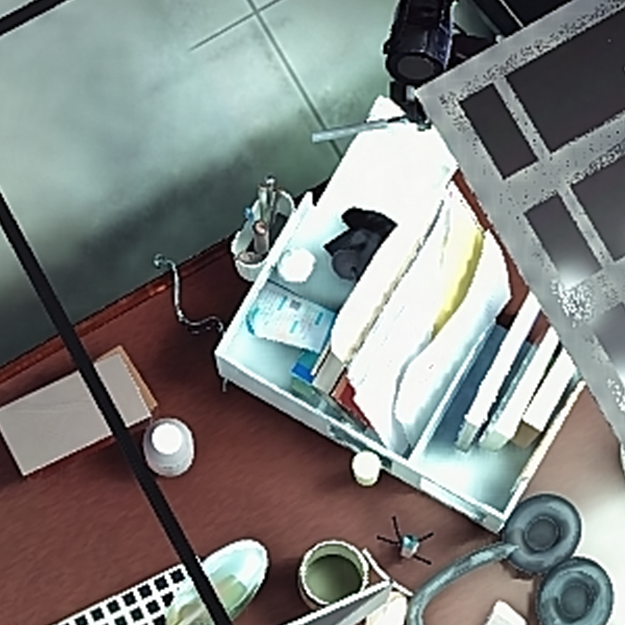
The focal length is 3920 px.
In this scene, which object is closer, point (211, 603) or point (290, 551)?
point (211, 603)

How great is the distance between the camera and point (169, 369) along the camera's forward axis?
14.396 ft

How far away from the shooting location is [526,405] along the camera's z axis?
4.169 metres

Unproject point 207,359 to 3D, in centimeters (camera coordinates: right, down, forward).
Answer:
(-11.8, 5.2, 438.9)

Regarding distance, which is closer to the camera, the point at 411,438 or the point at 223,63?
the point at 411,438

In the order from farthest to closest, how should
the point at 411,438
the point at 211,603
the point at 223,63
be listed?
the point at 223,63 → the point at 411,438 → the point at 211,603

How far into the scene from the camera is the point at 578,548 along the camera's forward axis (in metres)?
4.357

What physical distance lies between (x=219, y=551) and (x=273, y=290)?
0.979 feet

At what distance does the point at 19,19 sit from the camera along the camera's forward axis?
251.4 centimetres

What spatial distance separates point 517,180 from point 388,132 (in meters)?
1.877

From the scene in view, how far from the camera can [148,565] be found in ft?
14.298

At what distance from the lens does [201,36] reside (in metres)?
5.225

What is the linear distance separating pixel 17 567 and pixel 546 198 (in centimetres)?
198.0

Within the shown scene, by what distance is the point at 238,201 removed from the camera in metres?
5.194

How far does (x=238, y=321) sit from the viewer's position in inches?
166.10

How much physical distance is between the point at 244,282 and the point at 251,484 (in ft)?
0.748

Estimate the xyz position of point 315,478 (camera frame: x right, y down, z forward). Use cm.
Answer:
(0.4, 18.5, 437.0)
